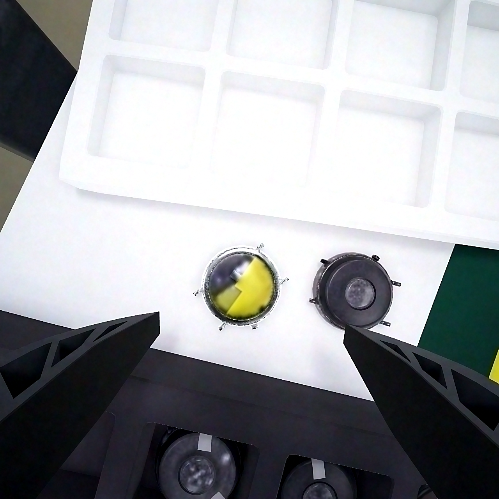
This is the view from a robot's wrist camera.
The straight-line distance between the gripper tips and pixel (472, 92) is 22.7 cm.
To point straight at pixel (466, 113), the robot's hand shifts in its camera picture up.
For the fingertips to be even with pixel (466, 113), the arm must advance 6.8 cm.
